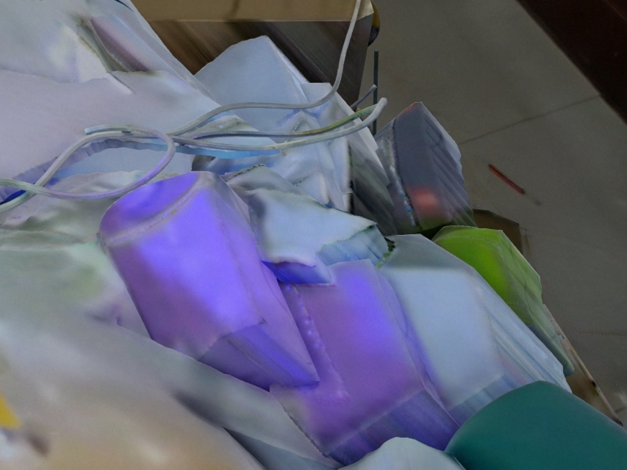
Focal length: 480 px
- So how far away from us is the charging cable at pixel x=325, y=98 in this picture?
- 0.33 m
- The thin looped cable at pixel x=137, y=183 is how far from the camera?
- 0.22 m
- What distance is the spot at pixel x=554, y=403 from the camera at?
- 0.21 m
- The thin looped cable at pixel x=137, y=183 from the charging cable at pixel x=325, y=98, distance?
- 0.16 m
